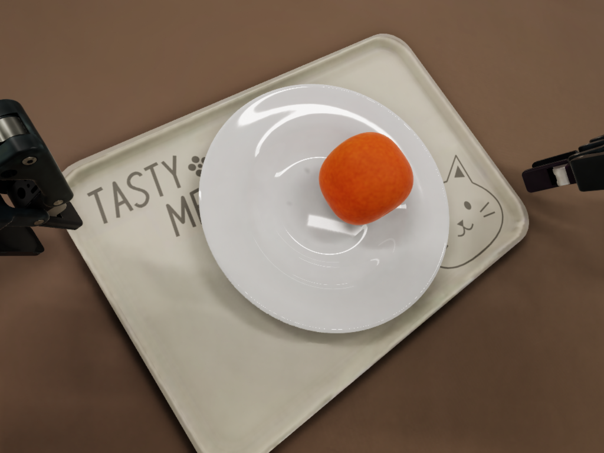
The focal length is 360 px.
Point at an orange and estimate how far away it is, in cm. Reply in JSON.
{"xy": [347, 179], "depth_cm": 27.7}
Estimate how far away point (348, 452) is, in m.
0.291
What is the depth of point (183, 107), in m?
0.335
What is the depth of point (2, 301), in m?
0.263
